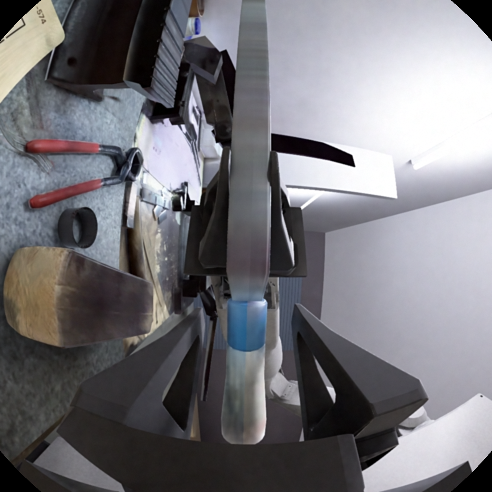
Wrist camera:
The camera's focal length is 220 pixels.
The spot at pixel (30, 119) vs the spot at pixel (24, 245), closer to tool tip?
The spot at pixel (24, 245).
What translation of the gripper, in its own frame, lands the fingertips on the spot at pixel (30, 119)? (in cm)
19 cm left, 14 cm up and 5 cm forward.
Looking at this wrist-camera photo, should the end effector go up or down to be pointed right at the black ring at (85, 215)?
Up.
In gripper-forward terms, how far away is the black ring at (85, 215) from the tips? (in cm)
11 cm.
